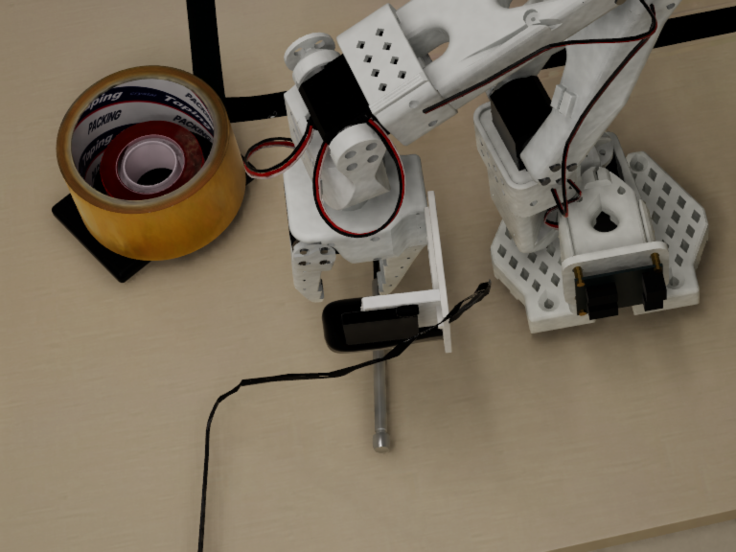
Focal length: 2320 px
Distance (the large yellow tape roll at (160, 230), the surface at (170, 143))	5.8 cm.
Euclidean distance the thin metal rod at (379, 401) to the surface at (185, 499)	10.9 cm.
dist the surface at (644, 306) to the flat black slab at (69, 212)	32.1 cm.
